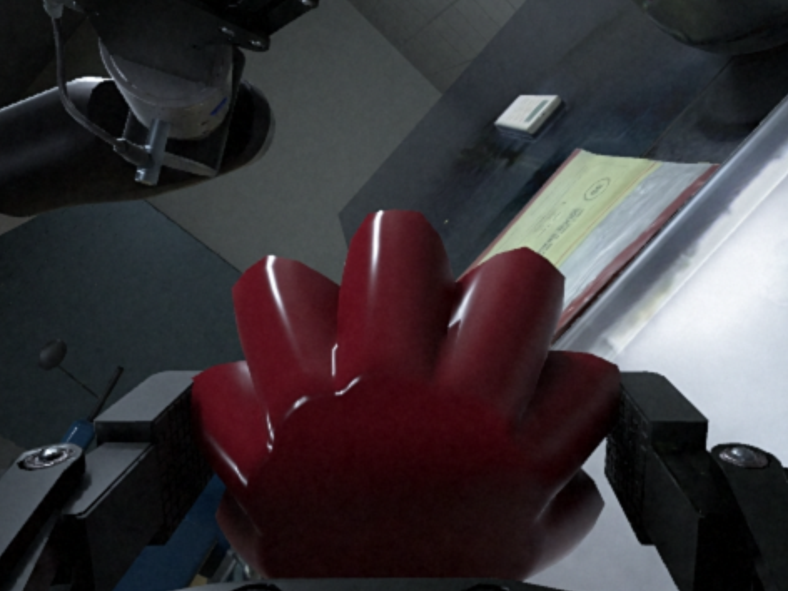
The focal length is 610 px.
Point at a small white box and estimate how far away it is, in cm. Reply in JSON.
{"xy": [531, 114], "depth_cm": 77.3}
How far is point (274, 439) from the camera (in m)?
0.07
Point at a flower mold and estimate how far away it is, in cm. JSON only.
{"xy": [448, 436], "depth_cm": 7.1}
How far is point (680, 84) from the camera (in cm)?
53.5
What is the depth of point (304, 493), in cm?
7.2
